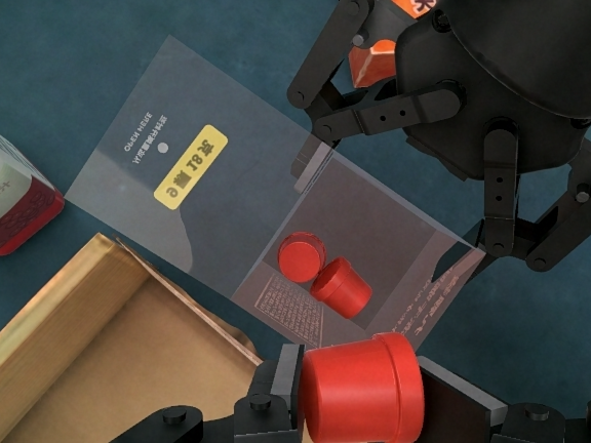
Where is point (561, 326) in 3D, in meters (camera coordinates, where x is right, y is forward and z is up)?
(0.205, 0.409, -0.081)

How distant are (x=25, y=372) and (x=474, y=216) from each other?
317mm

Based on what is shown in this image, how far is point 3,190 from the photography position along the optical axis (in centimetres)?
29.9

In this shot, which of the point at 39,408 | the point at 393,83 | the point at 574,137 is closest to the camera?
the point at 574,137

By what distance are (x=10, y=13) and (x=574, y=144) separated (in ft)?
1.28

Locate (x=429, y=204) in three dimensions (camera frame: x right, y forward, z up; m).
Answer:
(0.103, 0.415, 0.013)

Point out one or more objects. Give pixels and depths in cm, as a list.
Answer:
- red tapered container [293, 260]: 31.5 cm

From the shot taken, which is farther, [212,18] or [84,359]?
[212,18]

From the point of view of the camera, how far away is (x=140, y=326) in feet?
1.23

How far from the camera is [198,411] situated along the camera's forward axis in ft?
0.41

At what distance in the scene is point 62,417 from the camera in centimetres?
36.1

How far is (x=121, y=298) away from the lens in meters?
0.36

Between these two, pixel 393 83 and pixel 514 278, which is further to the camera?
pixel 514 278

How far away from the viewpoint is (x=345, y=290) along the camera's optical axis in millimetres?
314

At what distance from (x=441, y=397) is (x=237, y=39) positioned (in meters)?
0.35

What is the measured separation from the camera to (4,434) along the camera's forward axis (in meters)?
0.35

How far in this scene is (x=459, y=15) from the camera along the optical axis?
0.18 metres

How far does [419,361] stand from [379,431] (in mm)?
23
